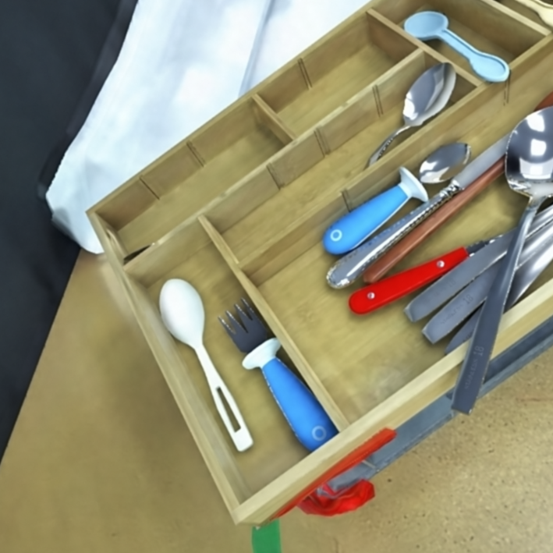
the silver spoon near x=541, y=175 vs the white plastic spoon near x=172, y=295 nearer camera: The silver spoon.
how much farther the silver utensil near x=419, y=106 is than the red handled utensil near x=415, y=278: 0.06 meters.
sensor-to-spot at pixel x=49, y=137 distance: 0.65 meters.
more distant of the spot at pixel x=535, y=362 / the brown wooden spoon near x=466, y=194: The spot at pixel x=535, y=362.
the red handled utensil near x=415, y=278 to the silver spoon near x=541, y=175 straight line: 0.12 meters.
